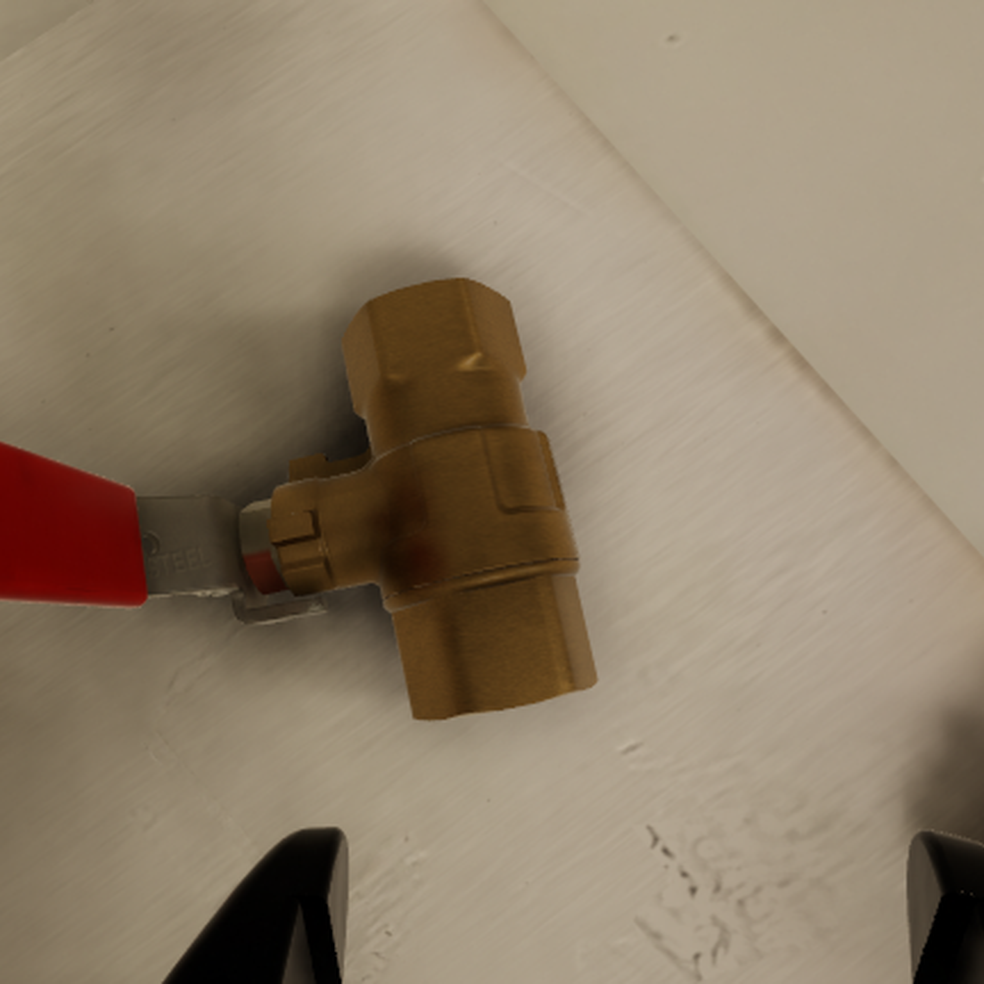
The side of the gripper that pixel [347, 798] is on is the left.
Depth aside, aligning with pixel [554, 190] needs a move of 1 centimeter to the right and 4 centimeters up.
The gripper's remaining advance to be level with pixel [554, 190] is 10 centimeters.
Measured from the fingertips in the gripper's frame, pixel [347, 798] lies 2 centimeters left, 4 centimeters down and 4 centimeters forward.
